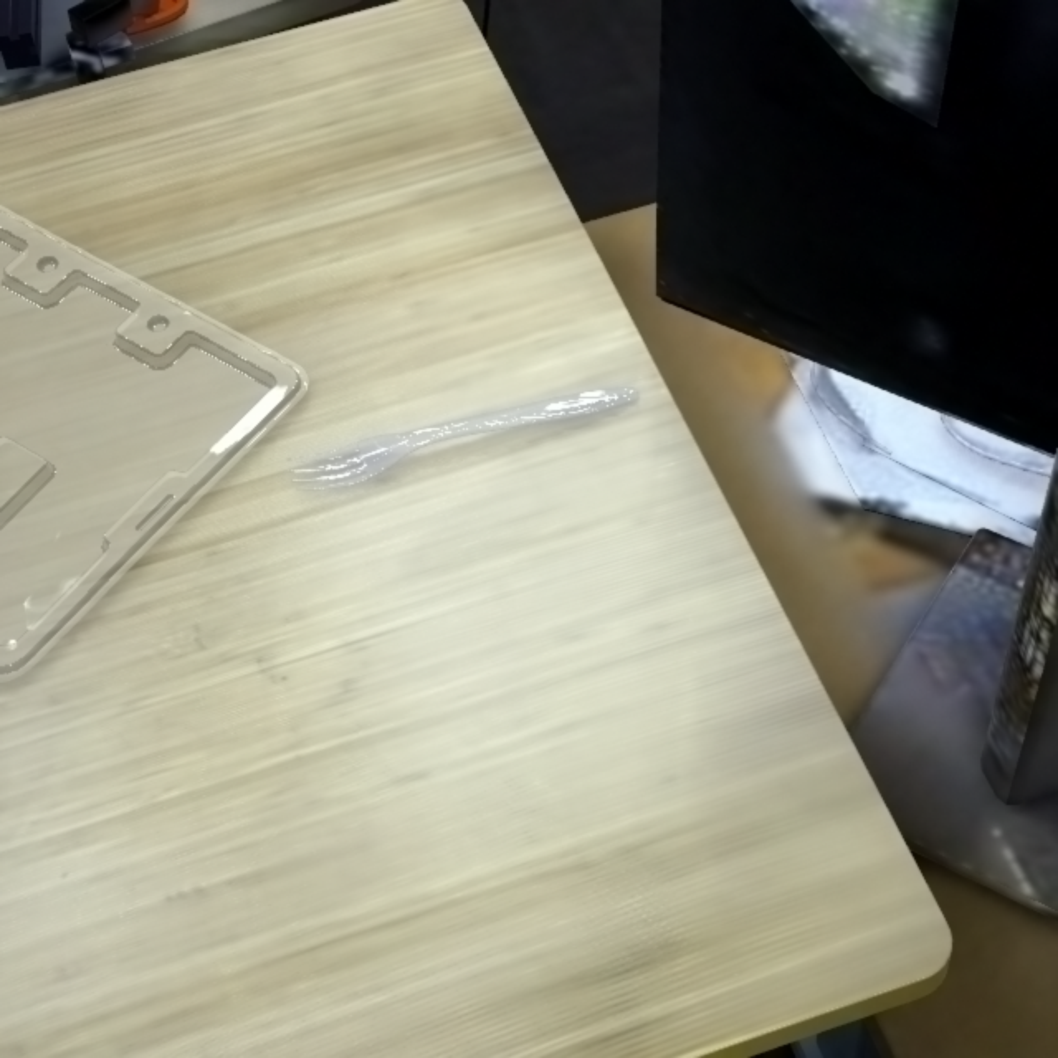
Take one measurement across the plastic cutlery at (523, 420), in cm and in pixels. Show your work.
Physical span ≈ 16.5 cm
Edge pixels: (315, 472), (636, 392)
Span in the image = √((636 − 315)² + (472 − 392)²) = 331 px
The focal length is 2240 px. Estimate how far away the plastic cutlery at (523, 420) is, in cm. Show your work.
Depth = focal length × physical span ÷ span in the image = 2240 × 16.5 ÷ 331 = 111.7 cm
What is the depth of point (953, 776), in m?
1.17
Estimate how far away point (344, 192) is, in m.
1.23
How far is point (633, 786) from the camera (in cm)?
99.2
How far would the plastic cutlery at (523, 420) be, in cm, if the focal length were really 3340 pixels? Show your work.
Depth = focal length × physical span ÷ span in the image = 3340 × 16.5 ÷ 331 = 166.5 cm
